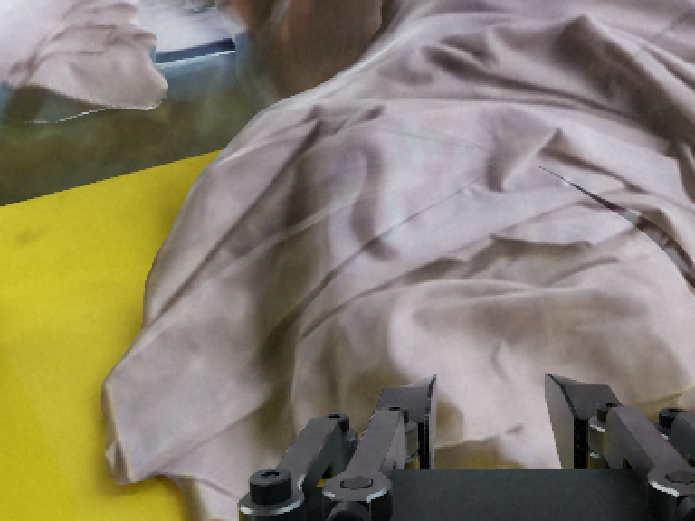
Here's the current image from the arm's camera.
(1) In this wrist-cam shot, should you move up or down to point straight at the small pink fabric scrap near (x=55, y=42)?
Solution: up
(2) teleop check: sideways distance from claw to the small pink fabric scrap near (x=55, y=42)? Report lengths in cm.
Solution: 25.0 to the left
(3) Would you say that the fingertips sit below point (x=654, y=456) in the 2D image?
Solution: no
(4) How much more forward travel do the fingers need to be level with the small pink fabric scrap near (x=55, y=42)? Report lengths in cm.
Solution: 23.6
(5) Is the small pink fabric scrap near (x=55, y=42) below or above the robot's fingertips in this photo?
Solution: above
